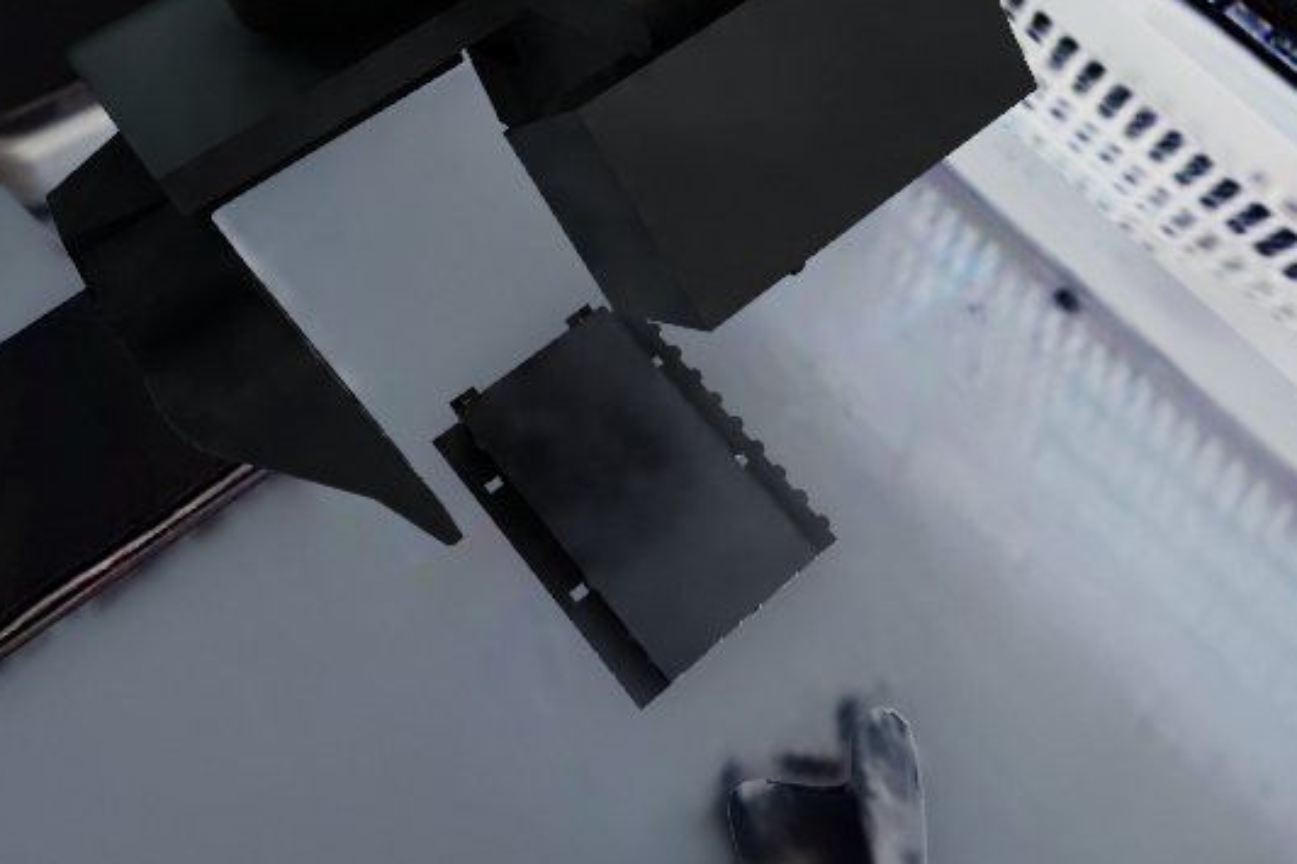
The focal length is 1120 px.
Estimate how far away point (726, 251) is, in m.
0.097
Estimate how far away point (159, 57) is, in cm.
16.4
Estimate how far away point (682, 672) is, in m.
0.276
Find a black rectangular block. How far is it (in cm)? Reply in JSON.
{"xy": [646, 449], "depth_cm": 29.7}
